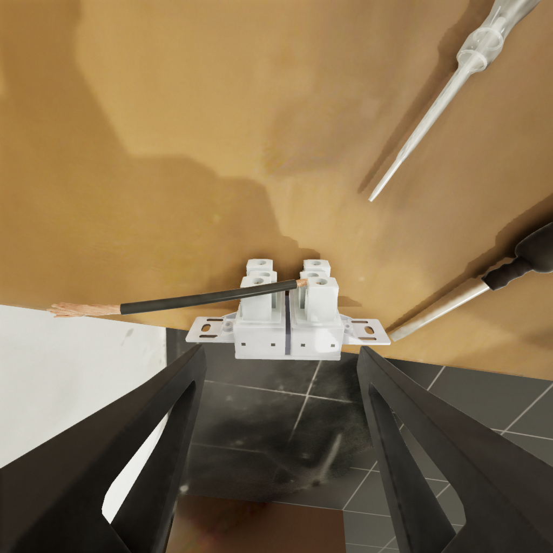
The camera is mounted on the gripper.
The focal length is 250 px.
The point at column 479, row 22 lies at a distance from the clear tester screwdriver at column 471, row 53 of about 17 millimetres.
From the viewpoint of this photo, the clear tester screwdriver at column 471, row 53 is 82 millimetres away.
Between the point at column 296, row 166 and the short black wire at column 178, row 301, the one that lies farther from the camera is the point at column 296, row 166.
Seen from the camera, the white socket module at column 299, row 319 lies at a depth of 107 millimetres.
